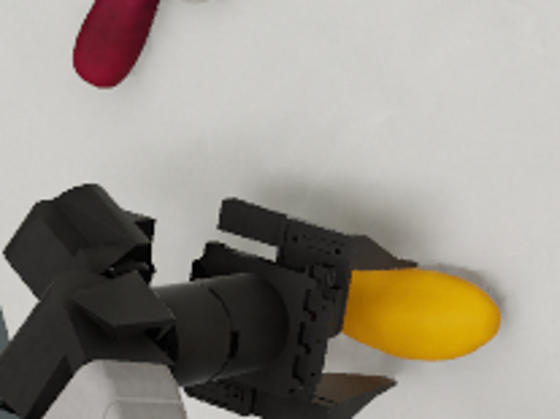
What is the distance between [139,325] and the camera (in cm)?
82.0

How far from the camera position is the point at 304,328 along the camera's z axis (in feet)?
3.104

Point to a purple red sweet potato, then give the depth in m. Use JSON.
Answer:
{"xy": [117, 31], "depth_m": 1.142}

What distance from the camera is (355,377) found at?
101.9 centimetres

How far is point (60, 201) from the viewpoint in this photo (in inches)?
35.58

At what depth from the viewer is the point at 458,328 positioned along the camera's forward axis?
3.280 feet
